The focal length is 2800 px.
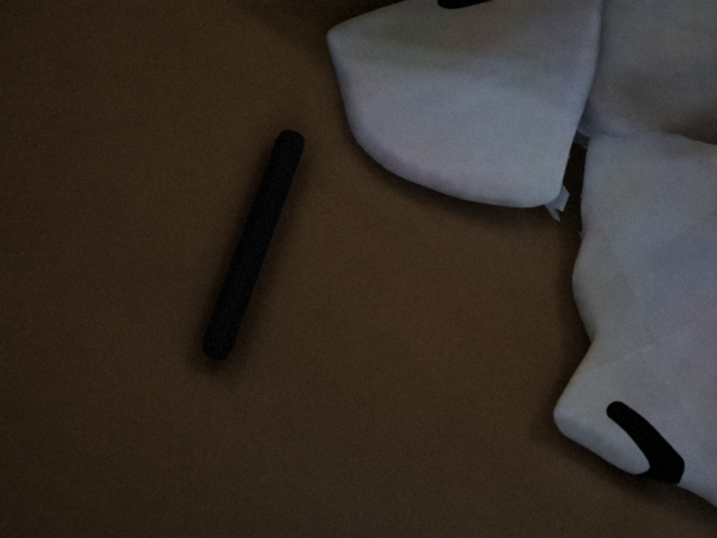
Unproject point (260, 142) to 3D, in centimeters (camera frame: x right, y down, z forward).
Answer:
(-3.5, -4.5, 98.7)

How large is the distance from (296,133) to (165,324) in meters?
0.082

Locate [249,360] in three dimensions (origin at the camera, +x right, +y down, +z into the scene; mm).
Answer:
(-37, 31, 950)

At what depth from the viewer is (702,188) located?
0.935 meters

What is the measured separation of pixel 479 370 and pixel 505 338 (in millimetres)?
16

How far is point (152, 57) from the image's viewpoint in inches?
39.21

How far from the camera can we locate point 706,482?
92.0 centimetres

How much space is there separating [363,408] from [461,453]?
0.037 m

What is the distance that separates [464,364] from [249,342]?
2.89 inches

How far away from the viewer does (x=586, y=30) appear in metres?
0.964

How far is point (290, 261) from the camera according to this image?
0.968 meters

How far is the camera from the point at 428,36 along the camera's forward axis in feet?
3.250

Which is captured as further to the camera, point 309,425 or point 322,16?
point 322,16

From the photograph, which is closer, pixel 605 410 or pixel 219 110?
pixel 605 410

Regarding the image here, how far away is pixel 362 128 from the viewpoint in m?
0.983

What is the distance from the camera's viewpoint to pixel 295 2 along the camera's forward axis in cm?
101.5
